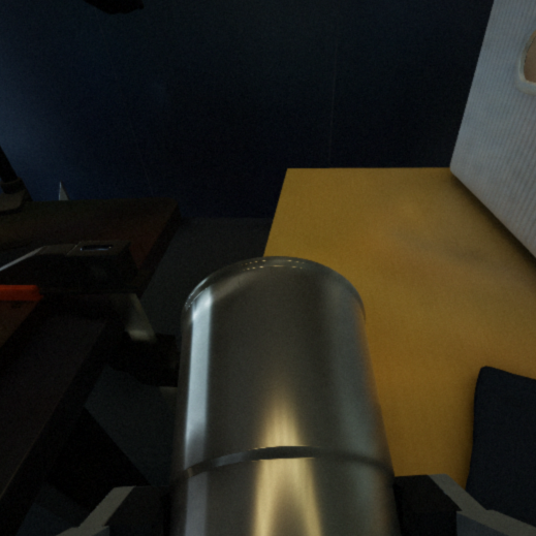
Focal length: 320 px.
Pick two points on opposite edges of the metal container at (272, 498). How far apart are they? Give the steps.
Real size ≈ 4.8 cm
Edge pixels: (173, 431), (385, 431)
Size in pixels = 385 - 173 = 212 px
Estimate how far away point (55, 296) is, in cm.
21.6
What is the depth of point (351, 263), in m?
0.238
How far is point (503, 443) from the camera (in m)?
0.129
